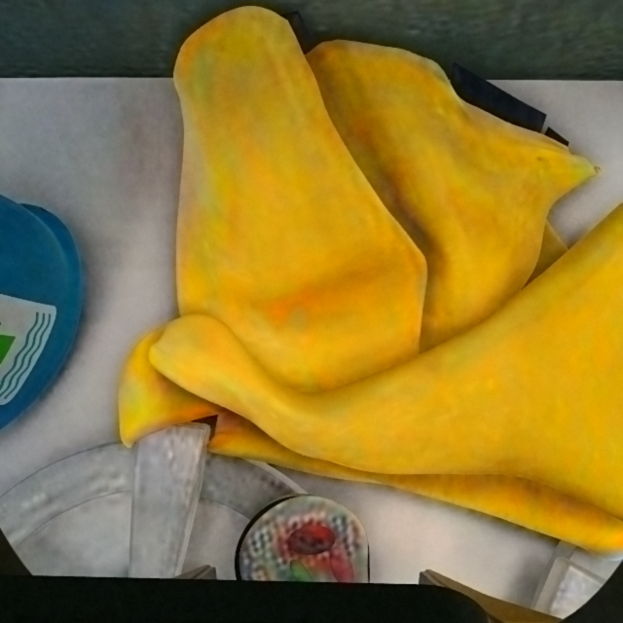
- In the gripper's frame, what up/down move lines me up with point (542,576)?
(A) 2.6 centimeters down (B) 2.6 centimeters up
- A
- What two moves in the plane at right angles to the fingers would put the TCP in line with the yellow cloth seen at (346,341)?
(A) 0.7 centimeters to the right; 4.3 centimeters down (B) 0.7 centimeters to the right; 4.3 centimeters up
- B
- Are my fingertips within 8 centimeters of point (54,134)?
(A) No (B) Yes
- A
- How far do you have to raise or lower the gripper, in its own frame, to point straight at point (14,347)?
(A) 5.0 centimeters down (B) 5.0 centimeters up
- B
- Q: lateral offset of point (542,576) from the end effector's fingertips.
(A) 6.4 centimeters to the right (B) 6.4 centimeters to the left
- A
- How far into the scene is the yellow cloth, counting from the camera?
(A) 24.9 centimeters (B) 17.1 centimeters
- B
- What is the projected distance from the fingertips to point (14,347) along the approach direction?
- 2.2 centimeters
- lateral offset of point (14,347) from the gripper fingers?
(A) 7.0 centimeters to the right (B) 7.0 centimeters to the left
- B
